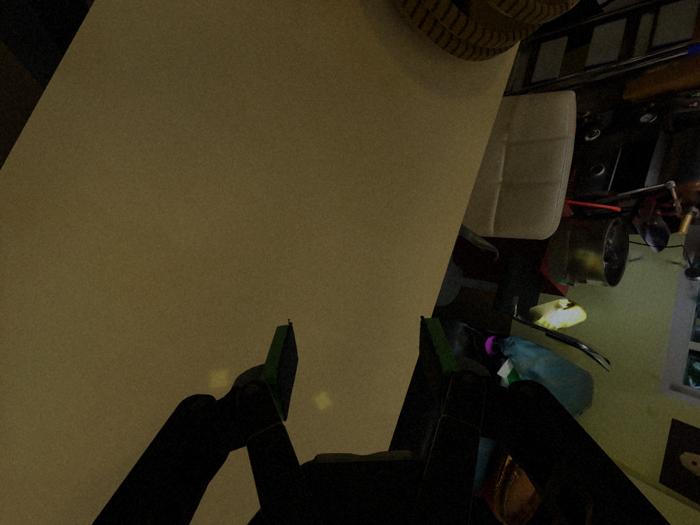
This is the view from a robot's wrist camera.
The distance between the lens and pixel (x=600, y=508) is 7 centimetres.
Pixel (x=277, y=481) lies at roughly 7 centimetres from the camera.
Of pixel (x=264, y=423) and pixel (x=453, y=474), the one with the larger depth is pixel (x=264, y=423).
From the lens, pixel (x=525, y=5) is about 40 centimetres away.
